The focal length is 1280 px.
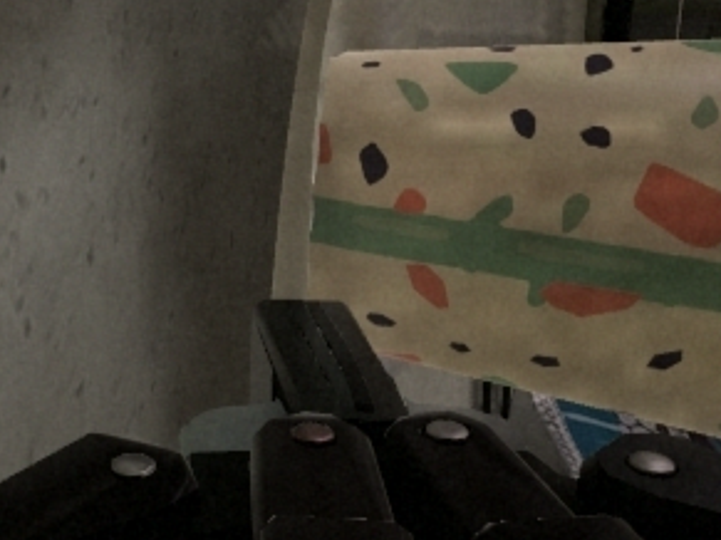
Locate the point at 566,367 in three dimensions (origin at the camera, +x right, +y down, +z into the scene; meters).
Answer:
(0.037, 0.018, 0.250)

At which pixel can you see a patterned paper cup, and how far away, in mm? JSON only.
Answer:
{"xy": [469, 243], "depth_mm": 240}

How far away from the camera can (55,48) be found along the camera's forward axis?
0.177 metres

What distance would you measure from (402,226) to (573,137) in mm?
34

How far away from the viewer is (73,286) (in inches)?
7.62

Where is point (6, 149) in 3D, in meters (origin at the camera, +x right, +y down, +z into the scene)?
(-0.047, -0.016, 0.167)

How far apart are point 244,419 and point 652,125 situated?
0.413 ft

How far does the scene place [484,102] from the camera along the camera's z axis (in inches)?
9.61

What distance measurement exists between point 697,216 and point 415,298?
2.01 inches

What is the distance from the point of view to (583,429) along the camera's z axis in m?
0.665

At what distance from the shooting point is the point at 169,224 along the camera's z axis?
9.10 inches

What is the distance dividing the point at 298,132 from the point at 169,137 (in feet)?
0.106

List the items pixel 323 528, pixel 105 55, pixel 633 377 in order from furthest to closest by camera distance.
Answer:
pixel 633 377
pixel 105 55
pixel 323 528

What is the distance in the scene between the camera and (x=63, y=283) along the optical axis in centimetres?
19.0

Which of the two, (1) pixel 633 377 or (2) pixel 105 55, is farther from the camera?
(1) pixel 633 377

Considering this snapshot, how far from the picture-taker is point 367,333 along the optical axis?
256mm

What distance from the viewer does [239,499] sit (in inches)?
4.86
